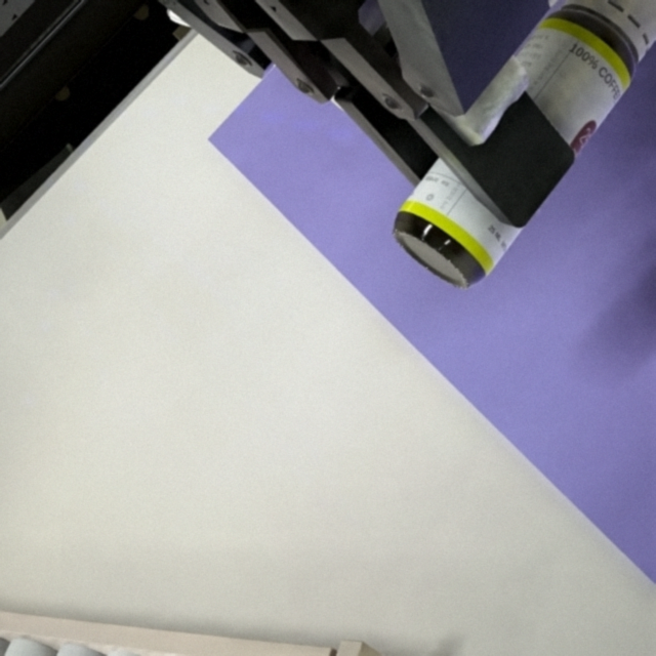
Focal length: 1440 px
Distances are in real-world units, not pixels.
[request] Distance from point (196, 139) to point (552, 291)?
[reply] That's roughly 244 mm.
[request] Is point (400, 605) more remote from the camera than point (175, 567)? (Y/N)
[reply] N
[request] What's the depth of point (552, 291) in this frame?
[reply] Approximately 394 mm.
[request] what depth is point (196, 139) at
[reply] That's 597 mm.
[request] Can you tell if point (605, 154) is more than 200 mm away from the camera? (Y/N)
[reply] Y
[request] Checking: how far is point (189, 624) from my camera right now?
[reply] Around 418 mm.
[request] How far off is point (358, 424) from whoever took this picture?
[reply] That's 420 mm.
